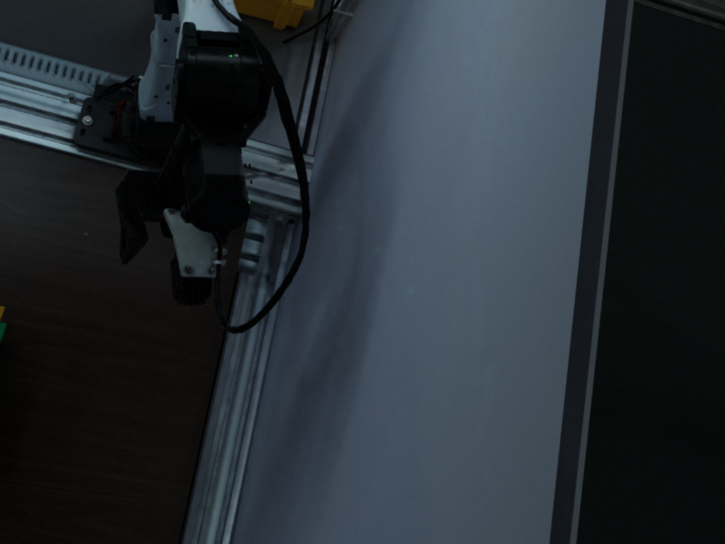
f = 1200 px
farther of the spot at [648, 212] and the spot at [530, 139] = spot at [648, 212]
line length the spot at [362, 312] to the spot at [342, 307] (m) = 0.1
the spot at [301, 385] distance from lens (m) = 1.4
